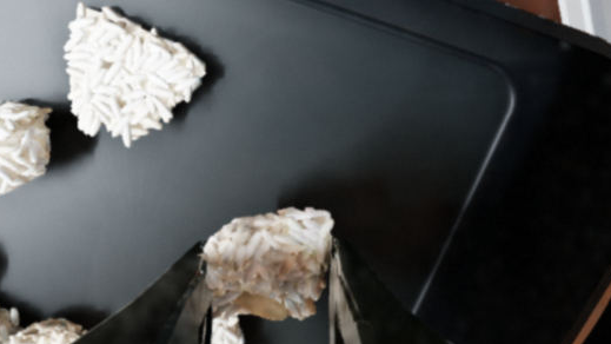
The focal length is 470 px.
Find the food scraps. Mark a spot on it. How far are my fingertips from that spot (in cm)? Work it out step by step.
Where the fingertips would meet: pixel (268, 270), depth ≈ 10.7 cm
Food scraps: pixel (286, 265), depth ≈ 9.6 cm
Forward = object depth − fingertip depth = 9.6 − 10.7 = -1.1 cm
Right of the fingertips ≈ 0.4 cm
Down from the fingertips ≈ -0.4 cm
Straight-line distance = √(forward² + right² + down²) = √((-1.1)² + 0.4² + (-0.4)²) = 1.2 cm
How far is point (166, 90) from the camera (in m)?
0.109
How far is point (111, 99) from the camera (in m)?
0.107
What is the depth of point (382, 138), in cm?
12.4
